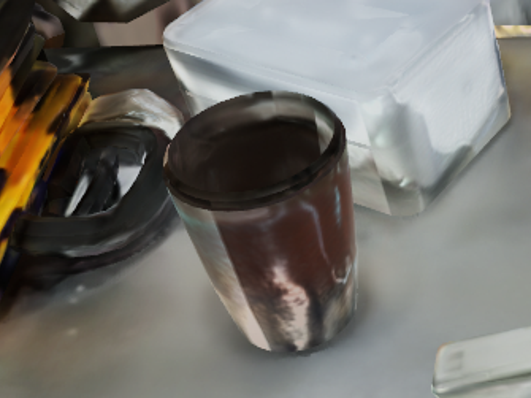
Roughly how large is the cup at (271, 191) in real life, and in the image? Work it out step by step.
Real size: about 13.3 cm
Edge pixels: (228, 99), (337, 333)
Size in pixels = sqrt((337 - 228)^2 + (333 - 99)^2) = 258 px
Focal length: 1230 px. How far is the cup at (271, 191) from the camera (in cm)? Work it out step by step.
Depth = focal length * real size / size in pixels = 1230 * 13.3 / 258 = 63.4 cm
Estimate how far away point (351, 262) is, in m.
0.624
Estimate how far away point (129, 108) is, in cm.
82.4
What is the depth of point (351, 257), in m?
0.623
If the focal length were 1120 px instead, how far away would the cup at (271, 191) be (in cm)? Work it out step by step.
Depth = focal length * real size / size in pixels = 1120 * 13.3 / 258 = 57.7 cm
